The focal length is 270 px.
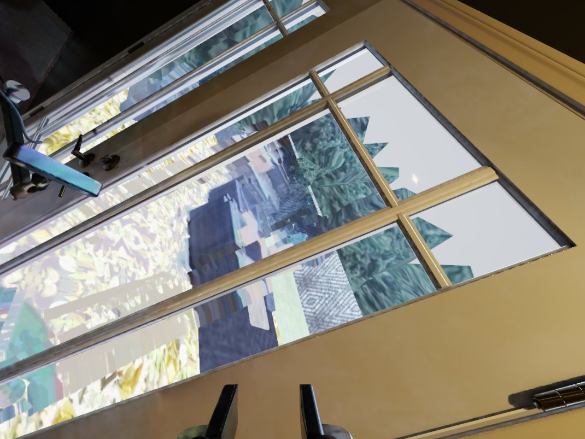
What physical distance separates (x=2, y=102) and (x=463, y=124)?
991mm

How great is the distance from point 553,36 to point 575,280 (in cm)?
47.9

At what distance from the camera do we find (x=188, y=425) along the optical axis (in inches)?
16.34

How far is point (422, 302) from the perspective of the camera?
37.8 cm

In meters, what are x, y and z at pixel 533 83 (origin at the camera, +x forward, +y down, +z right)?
(0.468, -0.240, 0.421)

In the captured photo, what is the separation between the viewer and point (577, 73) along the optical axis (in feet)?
1.422

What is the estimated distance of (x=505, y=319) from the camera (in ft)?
1.113

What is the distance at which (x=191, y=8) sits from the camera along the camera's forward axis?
136.9 cm

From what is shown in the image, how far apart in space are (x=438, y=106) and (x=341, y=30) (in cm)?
43.5

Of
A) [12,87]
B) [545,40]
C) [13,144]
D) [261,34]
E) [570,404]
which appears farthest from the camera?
[261,34]

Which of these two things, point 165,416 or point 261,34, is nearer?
point 165,416

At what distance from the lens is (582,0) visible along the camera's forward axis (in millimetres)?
515

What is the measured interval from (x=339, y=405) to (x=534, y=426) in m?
0.201

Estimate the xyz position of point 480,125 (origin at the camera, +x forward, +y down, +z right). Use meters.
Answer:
(0.466, -0.167, 0.326)

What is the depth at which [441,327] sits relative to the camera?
35.8 cm

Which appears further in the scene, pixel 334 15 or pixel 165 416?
pixel 334 15

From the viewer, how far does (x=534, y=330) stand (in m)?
0.326

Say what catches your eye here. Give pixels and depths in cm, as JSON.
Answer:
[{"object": "patio door", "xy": [255, 27], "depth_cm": 102.2}]
